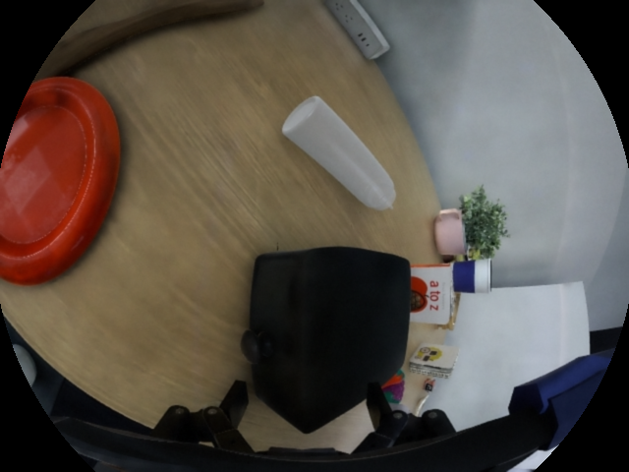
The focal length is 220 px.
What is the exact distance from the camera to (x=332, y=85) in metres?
0.281

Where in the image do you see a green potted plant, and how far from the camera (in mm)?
(478, 238), 455 mm

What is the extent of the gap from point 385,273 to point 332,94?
0.257 m

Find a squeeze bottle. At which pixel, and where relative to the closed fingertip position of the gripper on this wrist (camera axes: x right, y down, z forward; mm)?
(360, 163), offset (52, -188, 76)

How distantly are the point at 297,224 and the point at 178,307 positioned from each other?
130mm

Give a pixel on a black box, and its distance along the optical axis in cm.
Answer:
(304, 322), 12.2 cm

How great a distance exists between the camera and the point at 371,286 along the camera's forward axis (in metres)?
0.176

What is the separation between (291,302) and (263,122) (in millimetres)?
167

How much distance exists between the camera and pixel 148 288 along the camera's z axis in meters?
0.116

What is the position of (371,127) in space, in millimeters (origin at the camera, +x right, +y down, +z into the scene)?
(101, -192, 350)

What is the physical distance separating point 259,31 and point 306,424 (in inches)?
15.67

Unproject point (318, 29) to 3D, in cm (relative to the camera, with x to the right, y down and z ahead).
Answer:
(0.8, -37.6, 27.8)

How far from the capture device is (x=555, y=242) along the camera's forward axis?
1.565ft

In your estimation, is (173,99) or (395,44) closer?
(173,99)

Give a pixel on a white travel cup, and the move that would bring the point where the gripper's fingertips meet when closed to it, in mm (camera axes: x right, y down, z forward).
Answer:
(478, 276), offset (387, -19, 272)

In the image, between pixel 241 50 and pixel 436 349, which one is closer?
pixel 241 50

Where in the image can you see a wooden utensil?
(218, 8)

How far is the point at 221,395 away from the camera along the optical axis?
0.138 metres

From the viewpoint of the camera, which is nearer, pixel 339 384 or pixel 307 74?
pixel 339 384

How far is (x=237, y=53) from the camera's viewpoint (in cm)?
16.9

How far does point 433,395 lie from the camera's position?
1.763ft

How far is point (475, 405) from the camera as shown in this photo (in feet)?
1.381
